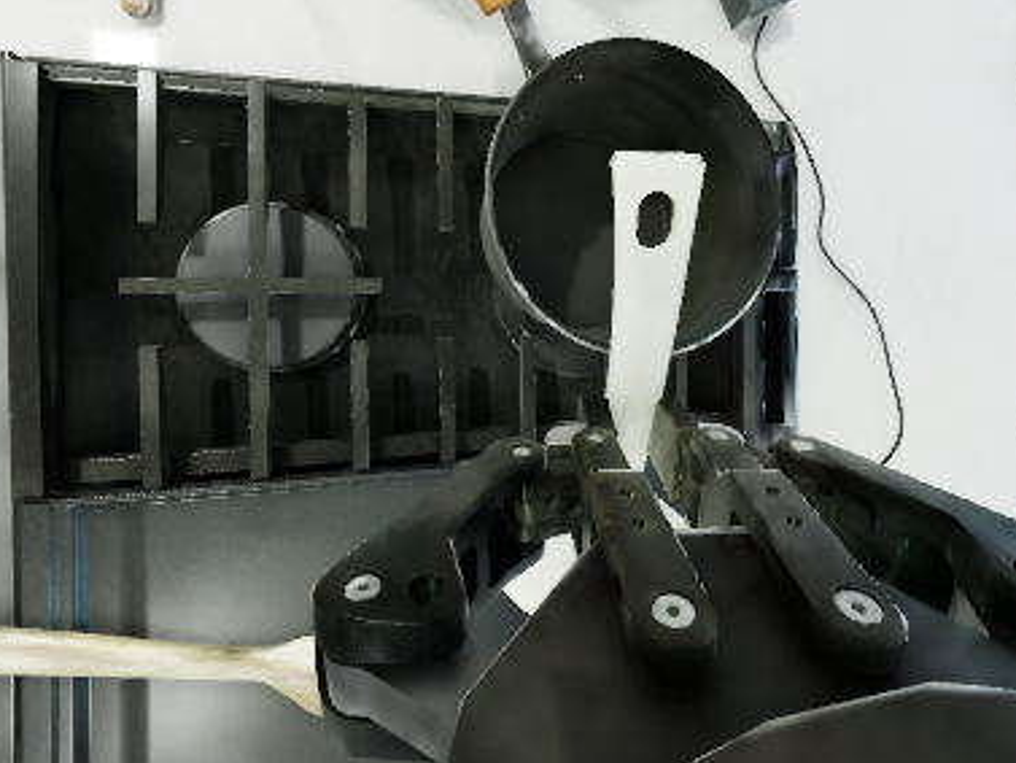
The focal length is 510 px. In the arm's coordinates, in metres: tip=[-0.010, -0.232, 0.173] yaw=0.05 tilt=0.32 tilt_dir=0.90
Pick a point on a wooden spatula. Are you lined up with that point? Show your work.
Wooden spatula: at (208, 661)
Going straight down, the gripper lands at: (492, 352)
Error right in the picture ≈ -0.186 m
Error up in the picture ≈ -0.183 m
Picture right, in the arm's axes = (cos(yaw), sin(yaw)) = (cos(0.05), sin(0.05)) = (0.999, 0.050)
Picture up, in the arm's axes = (-sin(yaw), cos(yaw)) = (-0.050, 0.999)
Move = error right × picture right + error up × picture up = -0.186 × (0.999, 0.050) + (-0.183) × (-0.050, 0.999) = (-0.177, -0.192) m
Target = tip + move = (-0.010, -0.232) + (-0.177, -0.192) = (-0.187, -0.424) m
Length of the move = √((-0.177)² + (-0.192)²) = 0.261 m
Lined up (within 0.02 m)? 0.261 ≥ 0.02, so no
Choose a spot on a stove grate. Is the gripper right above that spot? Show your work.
Stove grate: at (25, 82)
Going straight down, the gripper lands at: (492, 352)
Error right in the picture ≈ -0.280 m
Error up in the picture ≈ 0.165 m
Picture right, in the arm's axes = (cos(yaw), sin(yaw)) = (cos(0.05), sin(0.05)) = (0.999, 0.050)
Picture up, in the arm's axes = (-sin(yaw), cos(yaw)) = (-0.050, 0.999)
Move = error right × picture right + error up × picture up = -0.280 × (0.999, 0.050) + 0.165 × (-0.050, 0.999) = (-0.288, 0.151) m
Target = tip + move = (-0.010, -0.232) + (-0.288, 0.151) = (-0.298, -0.081) m
Length of the move = √((-0.288)² + 0.151²) = 0.325 m
Lined up (within 0.02 m)? 0.325 ≥ 0.02, so no
